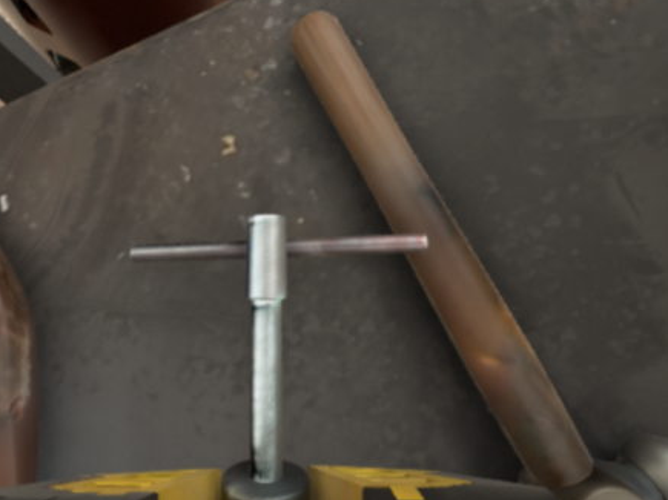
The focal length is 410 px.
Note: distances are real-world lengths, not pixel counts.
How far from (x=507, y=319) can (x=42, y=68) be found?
41.6 centimetres

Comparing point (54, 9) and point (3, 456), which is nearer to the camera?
point (3, 456)

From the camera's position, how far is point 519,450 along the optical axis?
0.530 ft

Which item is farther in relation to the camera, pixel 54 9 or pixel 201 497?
pixel 54 9

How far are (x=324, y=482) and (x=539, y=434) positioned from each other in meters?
0.098

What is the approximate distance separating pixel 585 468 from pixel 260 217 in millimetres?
140

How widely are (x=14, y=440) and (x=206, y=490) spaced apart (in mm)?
98

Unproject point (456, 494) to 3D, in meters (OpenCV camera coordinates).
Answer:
(0.015, 0.032, 0.060)

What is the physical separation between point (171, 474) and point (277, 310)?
4.3 centimetres

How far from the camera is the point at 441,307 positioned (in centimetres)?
16.0

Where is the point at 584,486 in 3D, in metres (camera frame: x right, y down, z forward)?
(0.077, 0.076, 0.154)

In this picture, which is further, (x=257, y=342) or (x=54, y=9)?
(x=54, y=9)

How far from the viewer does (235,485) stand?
9.4 centimetres

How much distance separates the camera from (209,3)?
1.638 feet

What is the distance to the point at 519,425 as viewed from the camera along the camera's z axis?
157 millimetres

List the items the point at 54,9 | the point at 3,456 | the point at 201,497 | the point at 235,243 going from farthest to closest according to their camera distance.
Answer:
the point at 54,9 > the point at 3,456 > the point at 235,243 > the point at 201,497

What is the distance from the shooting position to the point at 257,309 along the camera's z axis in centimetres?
10.0

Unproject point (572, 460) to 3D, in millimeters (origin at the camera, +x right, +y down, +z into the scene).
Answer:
(75, 69, 156)

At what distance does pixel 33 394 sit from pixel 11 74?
0.294 m

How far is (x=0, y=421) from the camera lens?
0.422 feet

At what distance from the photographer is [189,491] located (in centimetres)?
7.2

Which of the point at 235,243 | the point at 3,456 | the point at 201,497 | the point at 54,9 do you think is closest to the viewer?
the point at 201,497

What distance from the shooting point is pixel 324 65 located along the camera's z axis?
0.157 m
